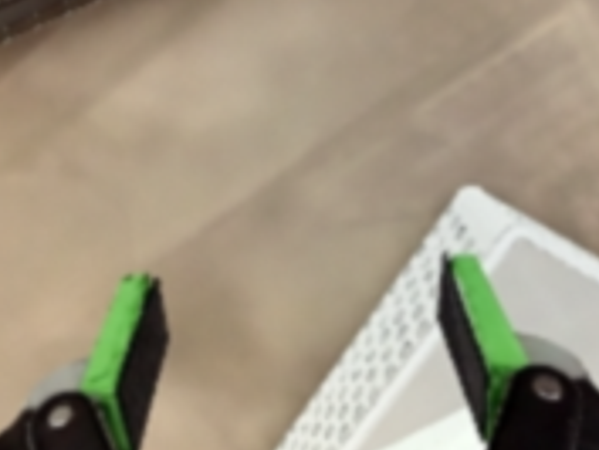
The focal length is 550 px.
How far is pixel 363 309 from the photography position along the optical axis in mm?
299

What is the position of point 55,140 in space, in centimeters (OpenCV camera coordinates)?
(-12.0, -4.4, 26.1)

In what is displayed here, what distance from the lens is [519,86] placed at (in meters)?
0.249

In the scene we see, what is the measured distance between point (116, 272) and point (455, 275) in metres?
0.204

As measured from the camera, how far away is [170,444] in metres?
0.338

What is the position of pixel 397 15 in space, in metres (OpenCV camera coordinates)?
(0.044, -0.097, 0.235)

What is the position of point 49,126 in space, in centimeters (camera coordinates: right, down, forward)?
(-12.3, -5.0, 25.8)

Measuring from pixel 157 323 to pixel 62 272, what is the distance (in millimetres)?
173

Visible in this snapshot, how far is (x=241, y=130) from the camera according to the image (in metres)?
0.259

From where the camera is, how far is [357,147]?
262 millimetres

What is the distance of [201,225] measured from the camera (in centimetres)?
28.0

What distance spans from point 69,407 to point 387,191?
192mm

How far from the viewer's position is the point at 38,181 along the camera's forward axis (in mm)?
270

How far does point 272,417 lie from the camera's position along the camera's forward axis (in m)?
0.329

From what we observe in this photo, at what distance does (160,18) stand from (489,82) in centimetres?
15.5

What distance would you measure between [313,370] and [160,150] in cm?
14.6

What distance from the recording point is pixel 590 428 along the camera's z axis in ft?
0.345
